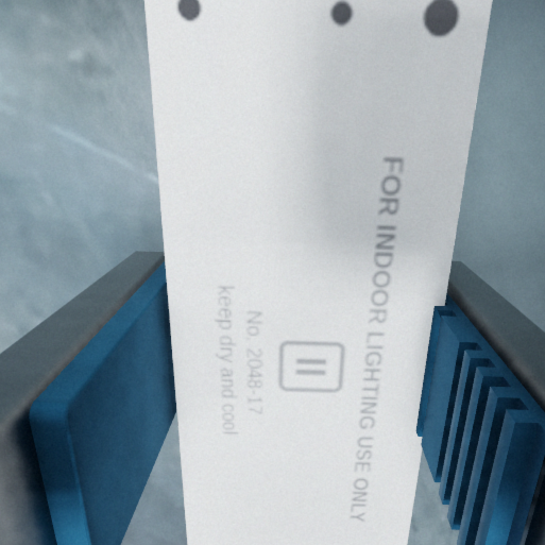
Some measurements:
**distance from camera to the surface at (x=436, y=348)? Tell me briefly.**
I'd say 0.063m.

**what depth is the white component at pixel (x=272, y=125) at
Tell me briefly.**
0.061m or so.

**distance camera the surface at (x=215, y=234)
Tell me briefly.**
0.065m.

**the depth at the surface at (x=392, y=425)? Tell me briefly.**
Estimated at 0.071m.

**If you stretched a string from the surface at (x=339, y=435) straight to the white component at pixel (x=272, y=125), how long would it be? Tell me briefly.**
Roughly 0.044m in a straight line.

